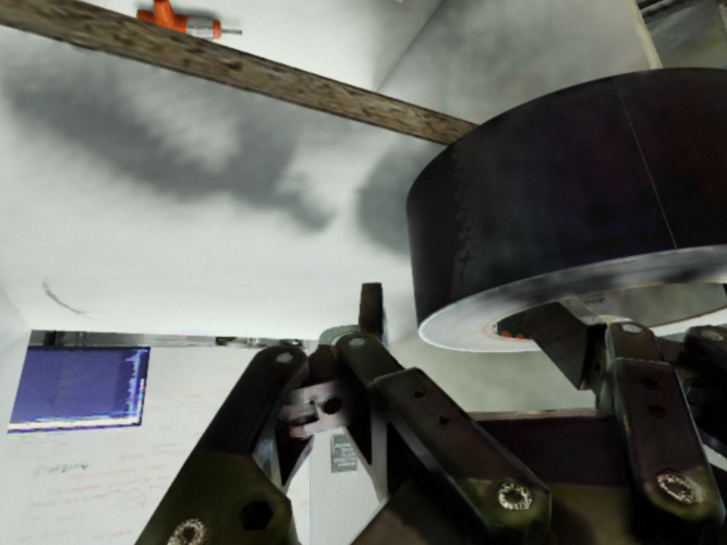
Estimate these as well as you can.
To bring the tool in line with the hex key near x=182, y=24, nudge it left.
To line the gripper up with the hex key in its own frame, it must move 12.8 centimetres up.
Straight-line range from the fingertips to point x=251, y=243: 9.0 centimetres.
